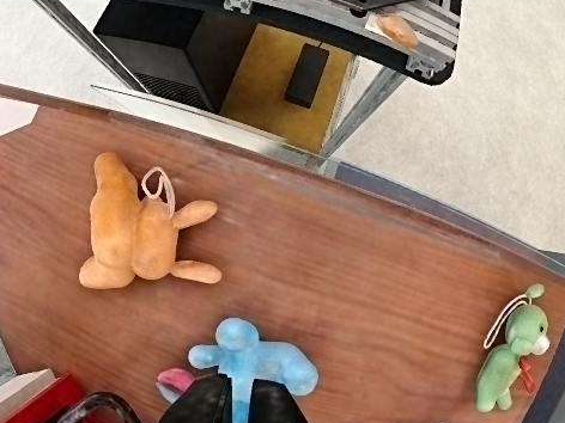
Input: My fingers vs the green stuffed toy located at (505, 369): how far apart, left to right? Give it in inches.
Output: For the green stuffed toy located at (505, 369): 6.3 in to the right.
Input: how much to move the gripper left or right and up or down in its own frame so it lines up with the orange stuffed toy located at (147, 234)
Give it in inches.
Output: The alignment correction needed for the orange stuffed toy located at (147, 234) in the tool frame is 1.9 in to the left and 2.3 in up.
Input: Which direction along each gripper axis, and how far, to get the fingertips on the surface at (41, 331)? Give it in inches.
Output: Measured from the fingertips in the end effector's frame, the surface at (41, 331) lies 5.8 in to the left, 0.4 in down and 2.7 in forward.
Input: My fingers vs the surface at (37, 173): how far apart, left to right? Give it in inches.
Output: For the surface at (37, 173): 5.6 in to the left.
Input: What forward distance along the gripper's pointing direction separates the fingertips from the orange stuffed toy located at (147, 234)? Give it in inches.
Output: Approx. 1.7 in.
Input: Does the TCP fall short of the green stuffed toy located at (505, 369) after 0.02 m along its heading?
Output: yes
